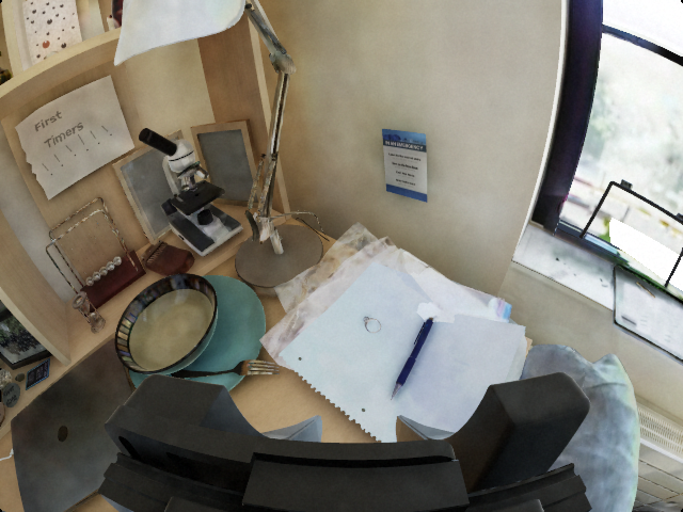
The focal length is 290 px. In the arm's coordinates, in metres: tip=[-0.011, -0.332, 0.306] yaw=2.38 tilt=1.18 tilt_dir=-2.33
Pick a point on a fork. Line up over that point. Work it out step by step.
Fork: at (242, 369)
Going straight down, the gripper lands at: (364, 468)
Offset right in the picture ≈ -0.168 m
Offset up in the picture ≈ 0.124 m
Picture right, in the arm's axes = (cos(yaw), sin(yaw)) = (cos(2.38), sin(2.38)) = (-0.724, 0.690)
Picture up, in the arm's axes = (-sin(yaw), cos(yaw)) = (-0.690, -0.724)
Move = offset right × picture right + offset up × picture up = -0.168 × (-0.724, 0.690) + 0.124 × (-0.690, -0.724) = (0.036, -0.206) m
Goal = tip + move = (-0.011, -0.332) + (0.036, -0.206) = (0.025, -0.538) m
Distance to move = √(0.036² + (-0.206)²) = 0.209 m
Lined up to begin with (within 0.02 m)? 0.209 ≥ 0.02, so no
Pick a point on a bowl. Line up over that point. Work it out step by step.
Bowl: at (186, 305)
Going straight down, the gripper lands at: (364, 468)
Offset right in the picture ≈ -0.309 m
Offset up in the picture ≈ 0.237 m
Picture right, in the arm's axes = (cos(yaw), sin(yaw)) = (cos(2.38), sin(2.38)) = (-0.724, 0.690)
Picture up, in the arm's axes = (-sin(yaw), cos(yaw)) = (-0.690, -0.724)
Move = offset right × picture right + offset up × picture up = -0.309 × (-0.724, 0.690) + 0.237 × (-0.690, -0.724) = (0.060, -0.385) m
Goal = tip + move = (-0.011, -0.332) + (0.060, -0.385) = (0.049, -0.717) m
Distance to move = √(0.060² + (-0.385)²) = 0.390 m
Lined up to begin with (within 0.02 m)? 0.390 ≥ 0.02, so no
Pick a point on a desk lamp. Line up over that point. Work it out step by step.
Desk lamp: at (260, 255)
Going straight down, the gripper lands at: (364, 468)
Offset right in the picture ≈ -0.189 m
Offset up in the picture ≈ 0.357 m
Picture right, in the arm's axes = (cos(yaw), sin(yaw)) = (cos(2.38), sin(2.38)) = (-0.724, 0.690)
Picture up, in the arm's axes = (-sin(yaw), cos(yaw)) = (-0.690, -0.724)
Move = offset right × picture right + offset up × picture up = -0.189 × (-0.724, 0.690) + 0.357 × (-0.690, -0.724) = (-0.109, -0.389) m
Goal = tip + move = (-0.011, -0.332) + (-0.109, -0.389) = (-0.120, -0.721) m
Distance to move = √((-0.109)² + (-0.389)²) = 0.404 m
Lined up to begin with (within 0.02 m)? 0.404 ≥ 0.02, so no
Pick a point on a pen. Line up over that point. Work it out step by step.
Pen: at (404, 370)
Going straight down, the gripper lands at: (364, 468)
Offset right in the picture ≈ 0.052 m
Offset up in the picture ≈ 0.118 m
Picture right, in the arm's axes = (cos(yaw), sin(yaw)) = (cos(2.38), sin(2.38)) = (-0.724, 0.690)
Picture up, in the arm's axes = (-sin(yaw), cos(yaw)) = (-0.690, -0.724)
Move = offset right × picture right + offset up × picture up = 0.052 × (-0.724, 0.690) + 0.118 × (-0.690, -0.724) = (-0.119, -0.050) m
Goal = tip + move = (-0.011, -0.332) + (-0.119, -0.050) = (-0.130, -0.382) m
Distance to move = √((-0.119)² + (-0.050)²) = 0.129 m
Lined up to begin with (within 0.02 m)? 0.129 ≥ 0.02, so no
